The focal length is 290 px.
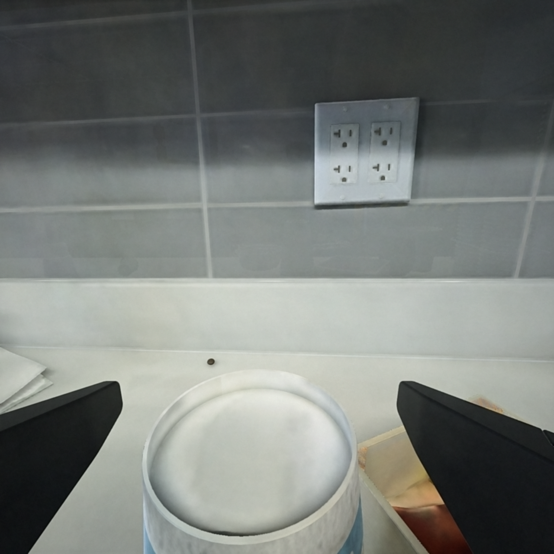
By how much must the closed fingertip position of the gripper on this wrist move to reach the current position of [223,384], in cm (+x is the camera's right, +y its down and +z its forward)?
(-1.5, 0.5, 2.0)

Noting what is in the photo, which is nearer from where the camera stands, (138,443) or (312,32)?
(138,443)

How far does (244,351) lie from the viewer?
42.2cm

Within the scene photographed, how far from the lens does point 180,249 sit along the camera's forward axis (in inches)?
15.86

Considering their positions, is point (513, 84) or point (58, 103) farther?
point (58, 103)

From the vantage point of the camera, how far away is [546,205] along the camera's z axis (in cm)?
34.8

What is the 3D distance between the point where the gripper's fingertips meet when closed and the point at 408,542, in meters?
0.118

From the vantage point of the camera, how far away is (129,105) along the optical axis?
0.357 meters

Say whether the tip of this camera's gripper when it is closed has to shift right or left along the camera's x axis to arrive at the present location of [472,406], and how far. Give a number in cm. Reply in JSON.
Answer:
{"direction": "right", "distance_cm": 5.1}

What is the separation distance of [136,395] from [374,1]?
1.648 ft

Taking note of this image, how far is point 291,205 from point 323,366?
214mm

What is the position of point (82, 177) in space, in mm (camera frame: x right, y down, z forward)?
(-258, -132, 387)

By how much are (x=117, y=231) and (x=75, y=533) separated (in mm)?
325

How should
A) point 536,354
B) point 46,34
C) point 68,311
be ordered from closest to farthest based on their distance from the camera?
point 46,34 < point 536,354 < point 68,311

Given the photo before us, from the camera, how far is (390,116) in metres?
0.330

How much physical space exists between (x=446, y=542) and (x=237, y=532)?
0.182 meters

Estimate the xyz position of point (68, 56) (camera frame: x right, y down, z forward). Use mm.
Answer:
(-249, -263, 348)

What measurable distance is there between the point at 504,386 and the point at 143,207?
1.628 feet

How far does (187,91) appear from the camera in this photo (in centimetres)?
34.7

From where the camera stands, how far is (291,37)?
0.323 metres

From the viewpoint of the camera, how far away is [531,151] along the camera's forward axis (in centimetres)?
33.4

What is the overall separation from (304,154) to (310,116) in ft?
0.137

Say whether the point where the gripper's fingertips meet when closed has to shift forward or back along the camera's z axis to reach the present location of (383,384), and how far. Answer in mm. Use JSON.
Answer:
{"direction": "forward", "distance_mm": 251}

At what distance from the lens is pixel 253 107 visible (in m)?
0.346

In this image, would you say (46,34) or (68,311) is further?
(68,311)

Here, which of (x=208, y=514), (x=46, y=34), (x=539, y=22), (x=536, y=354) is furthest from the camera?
(x=536, y=354)

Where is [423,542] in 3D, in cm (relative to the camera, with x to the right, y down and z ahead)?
(8.7, 15.9, 17.4)
